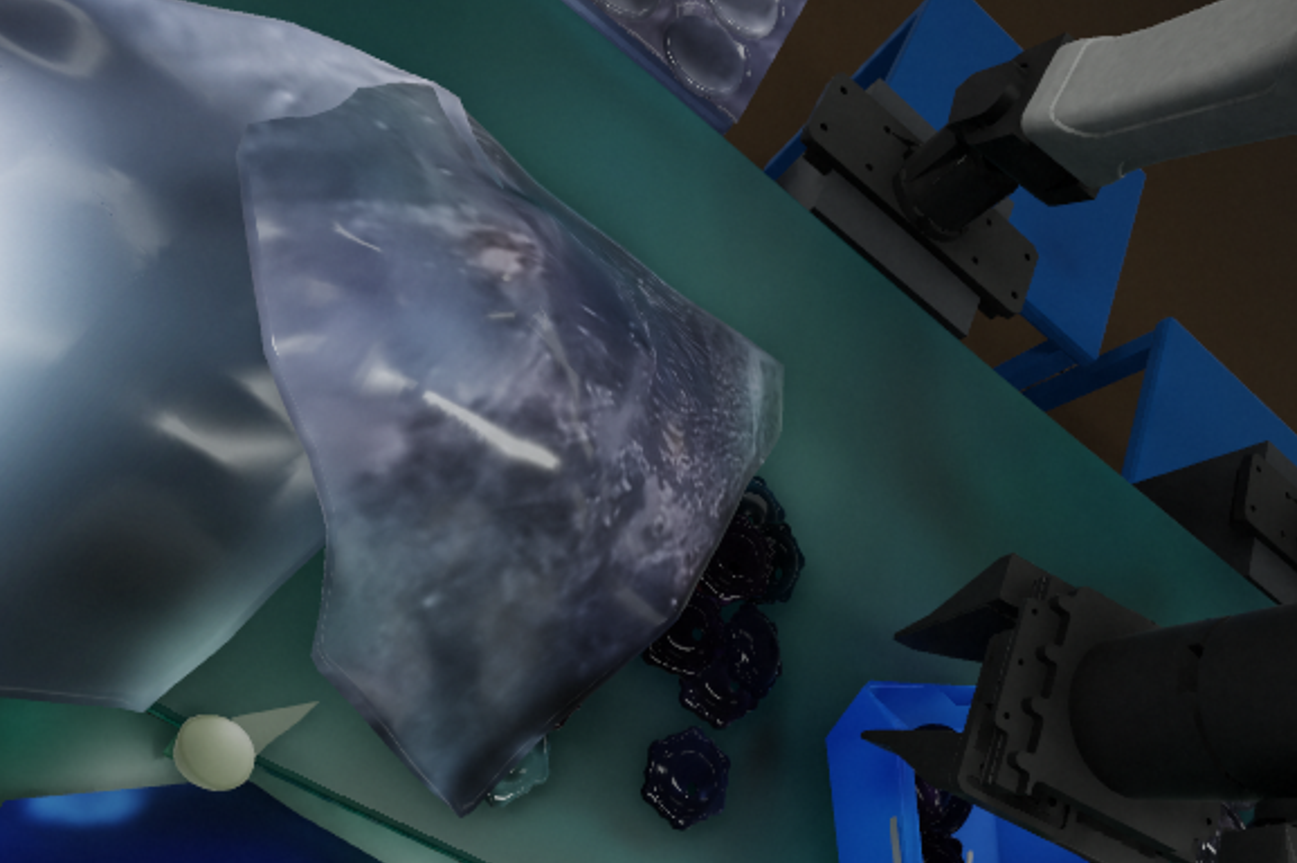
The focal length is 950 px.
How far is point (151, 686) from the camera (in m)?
0.352
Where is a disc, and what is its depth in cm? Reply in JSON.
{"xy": [693, 57], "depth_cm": 65.0}
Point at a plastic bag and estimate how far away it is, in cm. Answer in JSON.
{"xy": [39, 169], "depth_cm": 33.8}
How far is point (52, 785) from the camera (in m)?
0.365
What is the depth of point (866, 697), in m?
0.486
